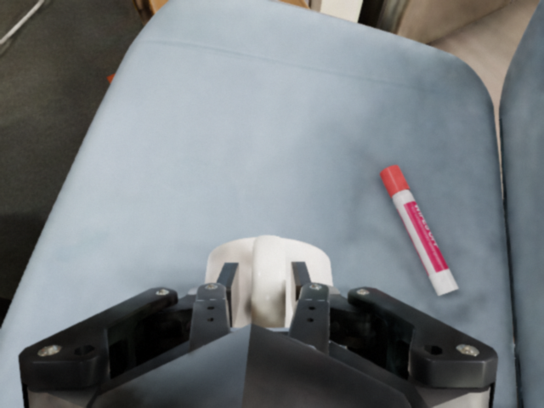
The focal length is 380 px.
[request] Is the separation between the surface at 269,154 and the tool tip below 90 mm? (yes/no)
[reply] No.
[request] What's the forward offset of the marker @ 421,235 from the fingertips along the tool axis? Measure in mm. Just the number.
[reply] 112
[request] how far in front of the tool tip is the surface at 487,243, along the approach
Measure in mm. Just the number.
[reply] 127
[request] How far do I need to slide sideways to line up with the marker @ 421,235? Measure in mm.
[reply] right: 128
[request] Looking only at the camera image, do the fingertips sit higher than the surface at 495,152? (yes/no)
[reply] No.
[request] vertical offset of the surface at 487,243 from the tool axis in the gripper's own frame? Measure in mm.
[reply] down: 12
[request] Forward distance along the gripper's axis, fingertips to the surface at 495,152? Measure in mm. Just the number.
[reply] 181
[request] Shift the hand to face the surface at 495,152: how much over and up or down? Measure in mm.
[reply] right: 224, up: 66
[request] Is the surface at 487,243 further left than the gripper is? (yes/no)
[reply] No.
